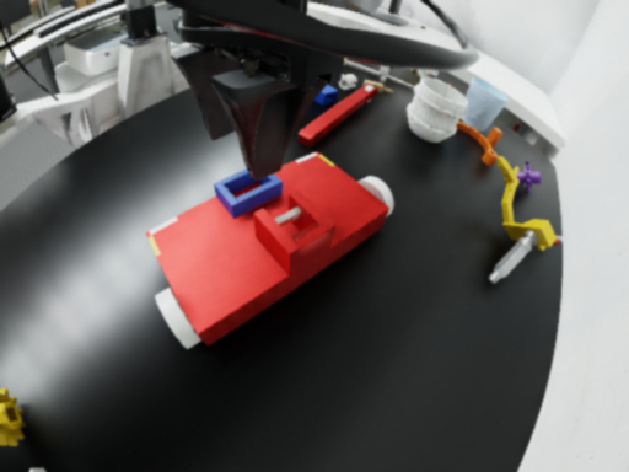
depth of the chassis located at (219, 271)
=> I'd estimate 0.168 m.
How far away from the viewer does the yellow branching bracket located at (532, 232) sit?
=> It's roughly 0.219 m from the lens.
What's the z-distance of point (75, 261) from the camera?
=> 0.179 m, roughly.
